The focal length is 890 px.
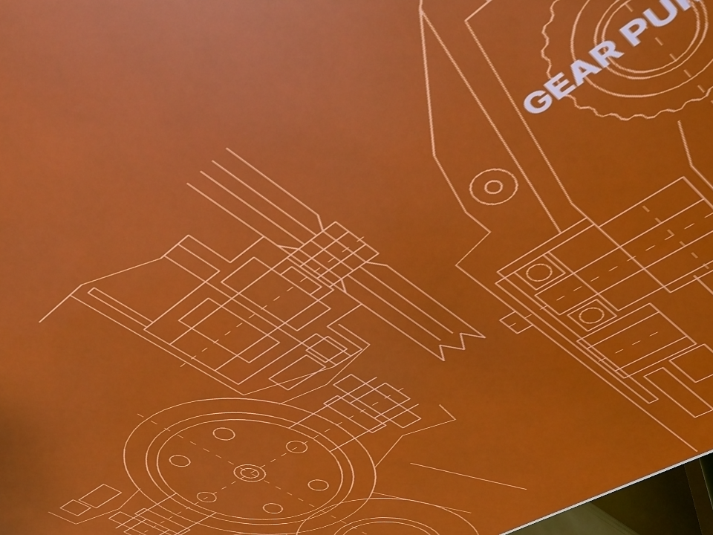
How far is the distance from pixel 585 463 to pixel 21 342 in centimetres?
23.9

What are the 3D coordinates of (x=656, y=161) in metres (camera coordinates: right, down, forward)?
(0.089, -0.031, 0.268)

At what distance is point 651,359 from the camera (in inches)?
13.13

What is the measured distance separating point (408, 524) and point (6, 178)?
0.253m

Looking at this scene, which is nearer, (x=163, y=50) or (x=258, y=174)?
(x=163, y=50)

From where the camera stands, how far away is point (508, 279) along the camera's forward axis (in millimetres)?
306

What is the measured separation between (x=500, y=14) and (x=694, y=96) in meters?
0.061

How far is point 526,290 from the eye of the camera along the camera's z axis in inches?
12.17

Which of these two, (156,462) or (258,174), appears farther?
(156,462)

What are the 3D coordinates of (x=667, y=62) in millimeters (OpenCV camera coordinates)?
(84, -55, 244)

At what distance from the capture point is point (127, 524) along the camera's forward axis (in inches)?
17.35

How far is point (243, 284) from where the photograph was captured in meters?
0.312

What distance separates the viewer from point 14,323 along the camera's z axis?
1.088ft

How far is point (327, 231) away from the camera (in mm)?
292

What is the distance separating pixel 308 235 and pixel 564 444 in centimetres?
15.6

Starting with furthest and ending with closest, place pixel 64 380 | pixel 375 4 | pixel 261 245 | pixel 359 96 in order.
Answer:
1. pixel 64 380
2. pixel 261 245
3. pixel 359 96
4. pixel 375 4

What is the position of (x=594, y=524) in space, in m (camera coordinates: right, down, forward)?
(0.344, 0.371, 1.298)

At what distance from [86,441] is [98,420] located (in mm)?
19

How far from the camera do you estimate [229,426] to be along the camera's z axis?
0.375 meters

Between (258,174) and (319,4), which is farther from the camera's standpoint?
(258,174)

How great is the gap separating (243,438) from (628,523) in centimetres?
116.7

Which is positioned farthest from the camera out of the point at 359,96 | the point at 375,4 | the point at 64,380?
the point at 64,380

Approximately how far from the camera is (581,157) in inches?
10.52
